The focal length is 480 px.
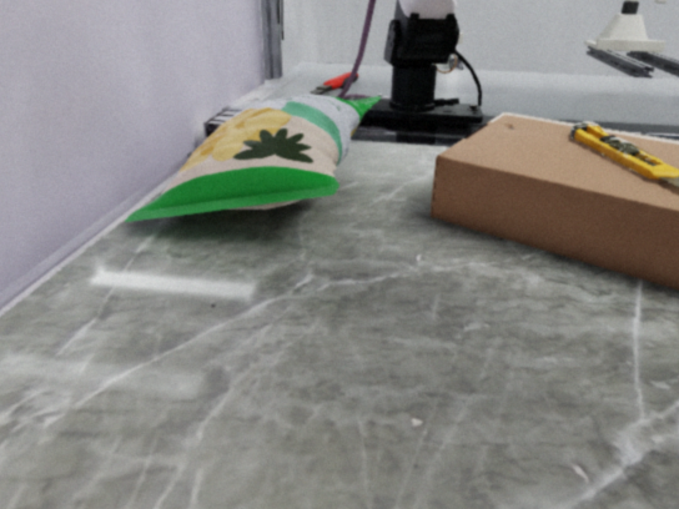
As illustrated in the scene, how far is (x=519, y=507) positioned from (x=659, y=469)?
0.237 ft

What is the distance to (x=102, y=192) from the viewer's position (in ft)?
1.717

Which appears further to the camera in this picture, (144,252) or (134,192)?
(134,192)

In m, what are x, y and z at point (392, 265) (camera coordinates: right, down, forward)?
(0.043, 0.005, 0.371)

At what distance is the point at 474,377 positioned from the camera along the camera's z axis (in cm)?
27.6

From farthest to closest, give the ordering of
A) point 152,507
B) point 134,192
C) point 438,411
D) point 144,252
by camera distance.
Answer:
point 134,192 > point 144,252 > point 438,411 > point 152,507

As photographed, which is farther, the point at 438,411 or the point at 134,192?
the point at 134,192

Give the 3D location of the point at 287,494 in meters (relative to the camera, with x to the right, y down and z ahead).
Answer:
(-0.021, 0.100, 0.224)

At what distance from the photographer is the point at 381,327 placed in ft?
1.023

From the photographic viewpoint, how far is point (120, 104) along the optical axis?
1.724 ft

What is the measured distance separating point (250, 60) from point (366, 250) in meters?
0.633

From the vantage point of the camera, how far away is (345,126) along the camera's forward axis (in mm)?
478

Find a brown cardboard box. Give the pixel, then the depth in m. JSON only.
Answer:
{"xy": [663, 223], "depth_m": 0.321}

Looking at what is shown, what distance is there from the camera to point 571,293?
338 mm

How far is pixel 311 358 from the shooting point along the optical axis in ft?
0.952

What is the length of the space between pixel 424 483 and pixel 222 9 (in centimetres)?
74.4

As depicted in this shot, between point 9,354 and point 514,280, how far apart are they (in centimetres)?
32.6

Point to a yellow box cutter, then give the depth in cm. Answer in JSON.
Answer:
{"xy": [642, 164], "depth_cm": 36.3}

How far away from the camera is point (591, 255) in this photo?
362 mm
